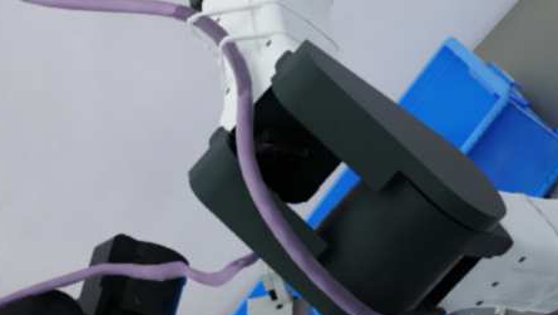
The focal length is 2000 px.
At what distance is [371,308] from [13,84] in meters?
1.054

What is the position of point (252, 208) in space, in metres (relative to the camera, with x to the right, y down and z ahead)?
(-0.012, 0.024, 0.950)

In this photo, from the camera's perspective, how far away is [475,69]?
5.515 ft

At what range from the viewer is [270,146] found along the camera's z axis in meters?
0.944

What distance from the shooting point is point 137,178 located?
6.564 ft

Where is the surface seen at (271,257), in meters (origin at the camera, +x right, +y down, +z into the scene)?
(-0.004, 0.048, 0.953)

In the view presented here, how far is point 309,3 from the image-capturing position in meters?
1.072

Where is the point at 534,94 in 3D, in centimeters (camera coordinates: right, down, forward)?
(22.7, -5.6, 177.2)

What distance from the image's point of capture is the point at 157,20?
6.319 ft

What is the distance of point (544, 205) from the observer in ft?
3.592

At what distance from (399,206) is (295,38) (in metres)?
0.120

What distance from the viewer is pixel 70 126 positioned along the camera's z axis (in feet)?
6.469

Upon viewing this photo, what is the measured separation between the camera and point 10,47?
193.2cm

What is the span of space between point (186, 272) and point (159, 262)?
7.3 centimetres

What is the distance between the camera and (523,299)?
105.7cm

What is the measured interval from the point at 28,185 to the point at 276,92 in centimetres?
108.9
